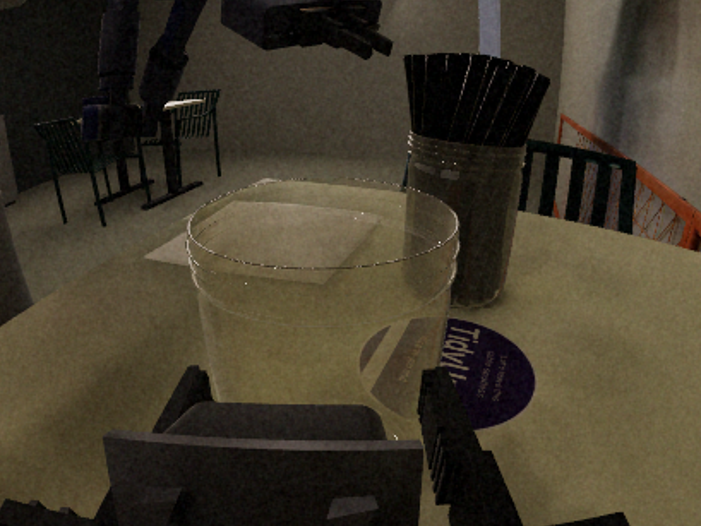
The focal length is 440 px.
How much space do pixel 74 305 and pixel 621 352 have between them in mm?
474

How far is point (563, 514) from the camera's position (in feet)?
0.567

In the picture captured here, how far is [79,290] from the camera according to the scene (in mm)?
374

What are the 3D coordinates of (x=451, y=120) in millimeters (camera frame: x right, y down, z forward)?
(73, -104, 303)

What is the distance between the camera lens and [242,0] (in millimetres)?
362

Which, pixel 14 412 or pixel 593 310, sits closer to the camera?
pixel 14 412

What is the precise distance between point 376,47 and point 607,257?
35.3 cm

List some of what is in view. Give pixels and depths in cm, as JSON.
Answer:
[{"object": "black straw", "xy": [504, 77], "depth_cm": 25.9}, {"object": "chair", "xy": [578, 170], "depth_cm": 84.0}]

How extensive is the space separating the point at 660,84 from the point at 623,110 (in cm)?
45.9

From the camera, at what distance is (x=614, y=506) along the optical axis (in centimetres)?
17.3

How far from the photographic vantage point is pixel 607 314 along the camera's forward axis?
1.139 feet

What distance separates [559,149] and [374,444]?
3.147 ft

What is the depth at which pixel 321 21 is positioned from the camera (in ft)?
1.234

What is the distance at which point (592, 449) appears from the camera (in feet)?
0.689

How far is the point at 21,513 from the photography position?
0.055 meters

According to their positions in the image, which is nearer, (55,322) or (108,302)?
(55,322)

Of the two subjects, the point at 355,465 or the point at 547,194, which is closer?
the point at 355,465

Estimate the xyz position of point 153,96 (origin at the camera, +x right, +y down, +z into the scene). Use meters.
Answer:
(-0.317, -0.279, 0.632)
